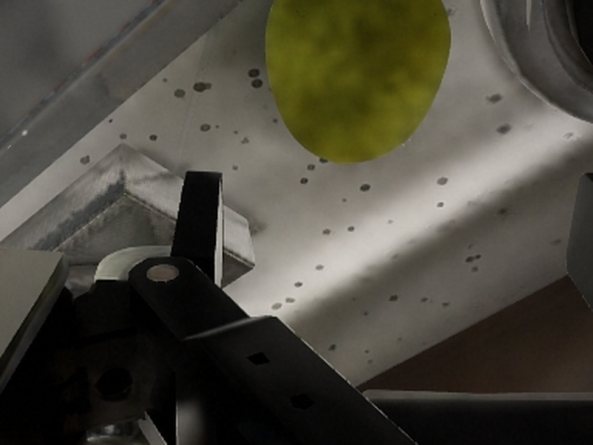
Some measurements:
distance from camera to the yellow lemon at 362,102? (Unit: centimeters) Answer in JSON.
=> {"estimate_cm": 17.2}
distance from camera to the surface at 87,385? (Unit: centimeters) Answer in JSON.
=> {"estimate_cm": 12.0}
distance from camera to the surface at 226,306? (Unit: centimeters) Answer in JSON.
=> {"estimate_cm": 11.3}
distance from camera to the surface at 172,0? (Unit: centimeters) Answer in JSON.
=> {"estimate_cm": 18.9}
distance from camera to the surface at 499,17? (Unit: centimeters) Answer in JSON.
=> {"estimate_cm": 20.1}
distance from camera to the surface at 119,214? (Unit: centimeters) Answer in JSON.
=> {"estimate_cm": 21.7}
